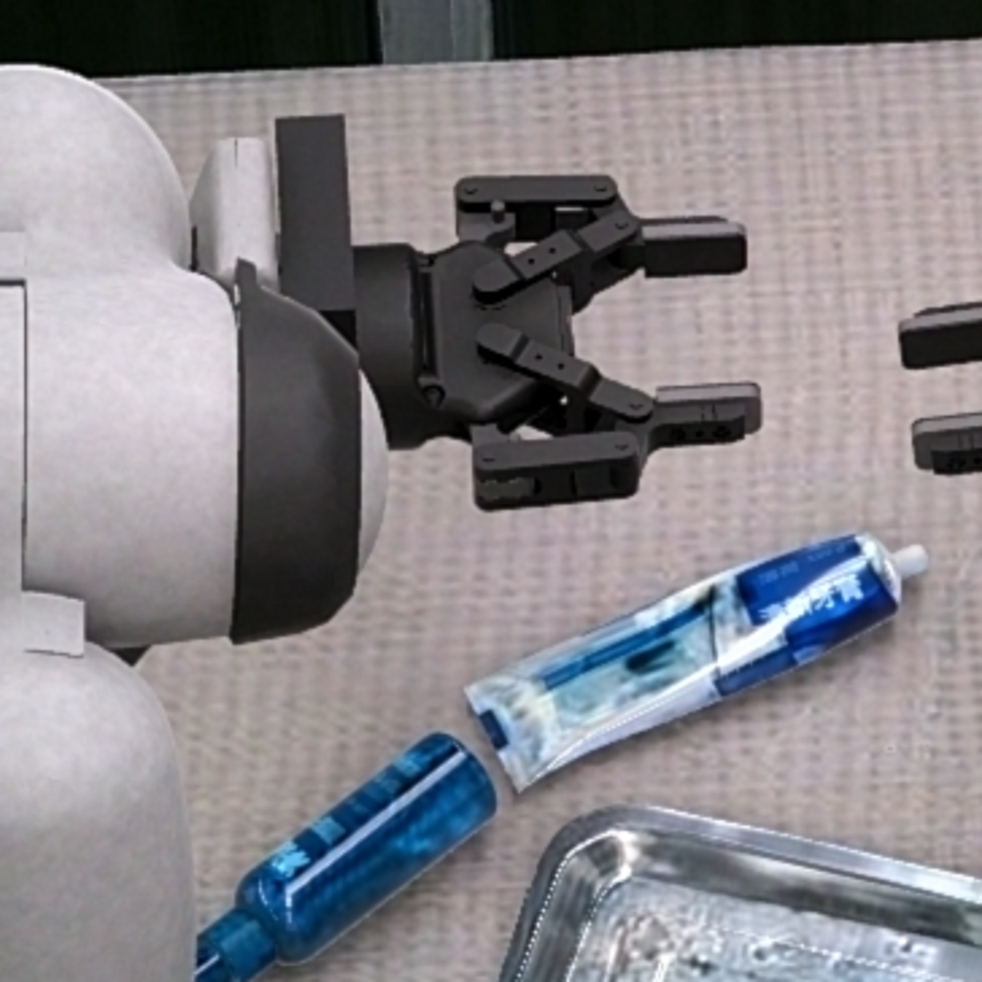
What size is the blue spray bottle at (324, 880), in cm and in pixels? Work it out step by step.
Physical size ≈ 12.8 cm
Edges: (221, 960), (480, 761)
Size in pixels = √((480 - 221)² + (960 - 761)²) = 327 px
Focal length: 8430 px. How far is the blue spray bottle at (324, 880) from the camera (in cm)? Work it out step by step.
Distance from the camera = focal length · physical size / size in pixels = 8430 · 12.8 / 327 = 330.0 cm
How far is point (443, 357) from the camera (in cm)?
301.6
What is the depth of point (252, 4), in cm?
390.5
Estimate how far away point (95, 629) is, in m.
2.527
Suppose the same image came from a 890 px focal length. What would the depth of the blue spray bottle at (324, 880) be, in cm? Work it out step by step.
Distance from the camera = focal length · physical size / size in pixels = 890 · 12.8 / 327 = 34.8 cm
